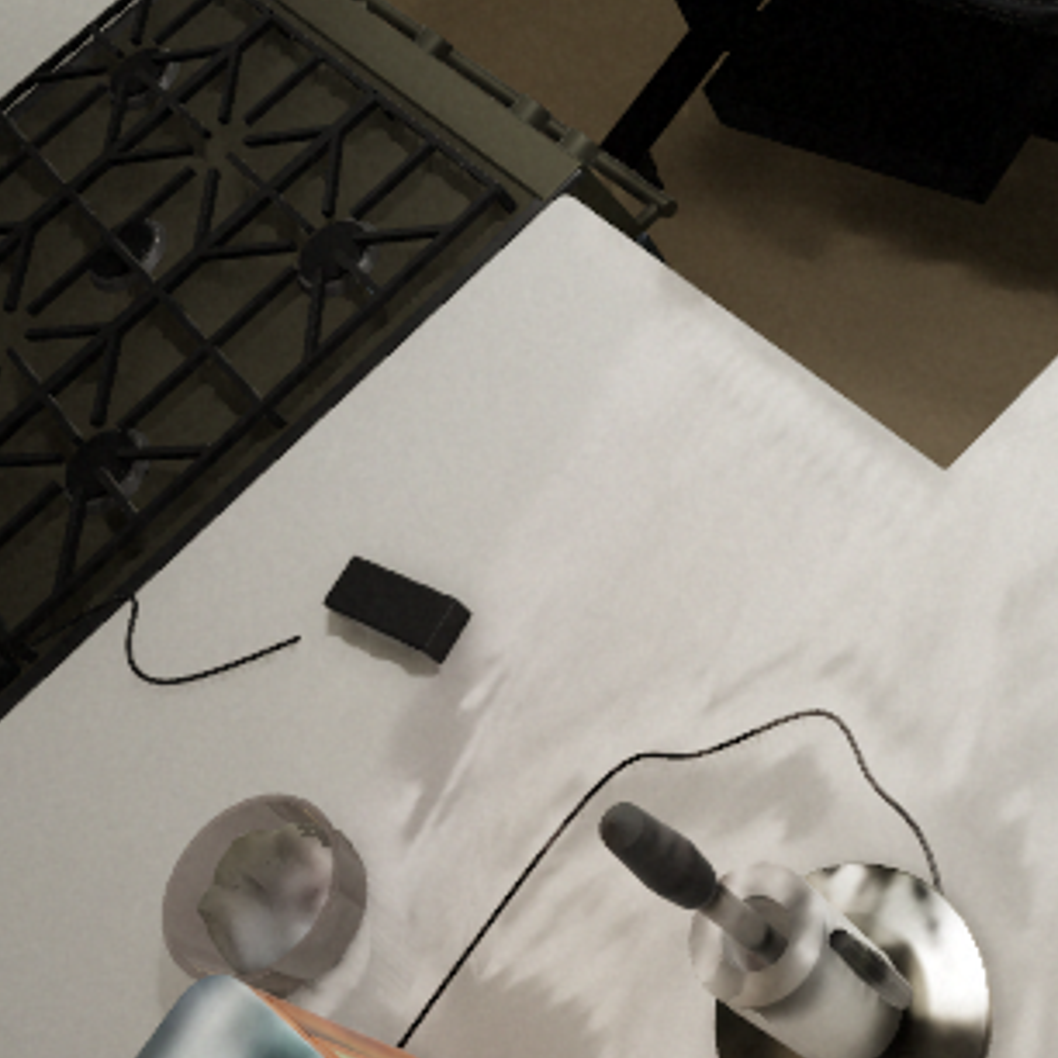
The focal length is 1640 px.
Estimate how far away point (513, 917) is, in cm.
114.2
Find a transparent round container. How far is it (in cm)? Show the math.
Pixel: (347, 907)
Edges: (197, 835), (330, 967)
Size in the image = sqrt((330 - 197)^2 + (967 - 835)^2) = 187 px
Real size: about 14.1 cm
Depth = focal length * real size / size in the image = 1640 * 14.1 / 187 = 123.7 cm
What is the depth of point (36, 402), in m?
1.582
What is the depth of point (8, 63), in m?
2.015
